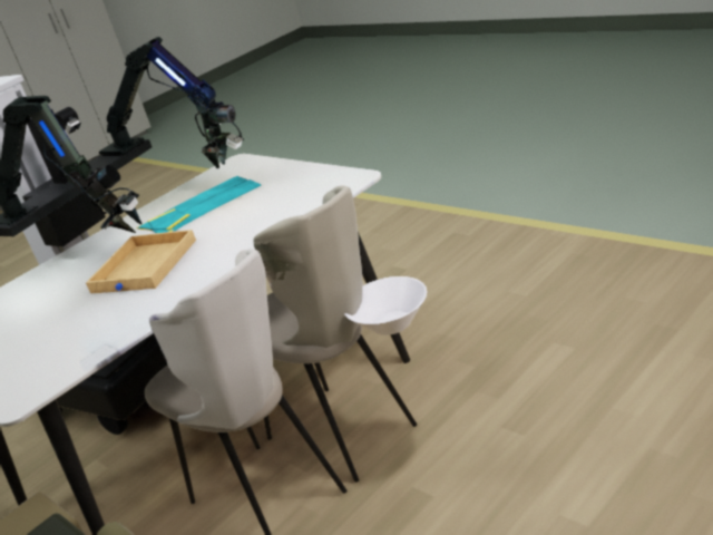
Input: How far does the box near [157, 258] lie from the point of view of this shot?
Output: Roughly 2.63 m.
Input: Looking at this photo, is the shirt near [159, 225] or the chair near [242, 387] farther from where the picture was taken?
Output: The shirt is further away.
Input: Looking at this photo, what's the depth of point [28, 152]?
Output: Looks like 2.96 m.
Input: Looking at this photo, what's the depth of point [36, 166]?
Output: About 2.99 m.
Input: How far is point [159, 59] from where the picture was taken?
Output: It's roughly 2.81 m from the lens.
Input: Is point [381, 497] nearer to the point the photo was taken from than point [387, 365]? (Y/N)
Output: Y
